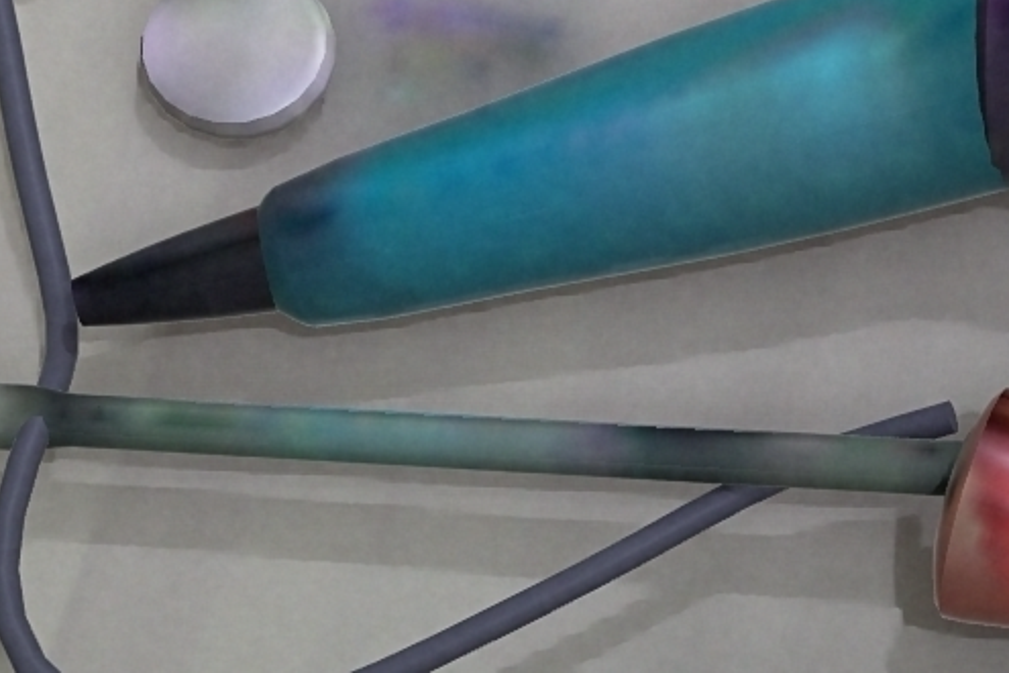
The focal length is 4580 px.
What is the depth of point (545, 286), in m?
0.434
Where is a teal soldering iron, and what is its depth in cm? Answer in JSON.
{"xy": [759, 168], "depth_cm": 42.2}
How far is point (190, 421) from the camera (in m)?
0.429
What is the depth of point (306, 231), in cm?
43.2
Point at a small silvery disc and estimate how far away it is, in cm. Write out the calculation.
Location: (282, 41)
Edges: (141, 50), (336, 50)
Span in pixels = 336 - 141 = 195 px
Physical span: about 2.0 cm
Depth = focal length * physical span / span in pixels = 4580 * 2.0 / 195 = 47.0 cm
